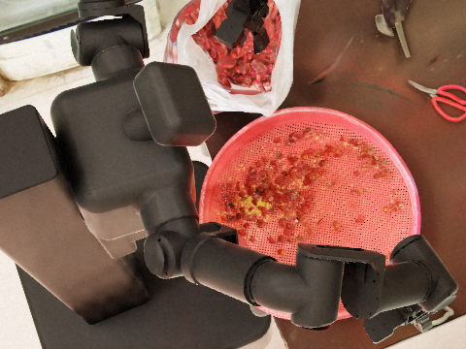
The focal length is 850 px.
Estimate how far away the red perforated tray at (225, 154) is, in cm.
199.3
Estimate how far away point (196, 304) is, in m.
2.386
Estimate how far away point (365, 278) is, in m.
1.366
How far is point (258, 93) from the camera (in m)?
2.046
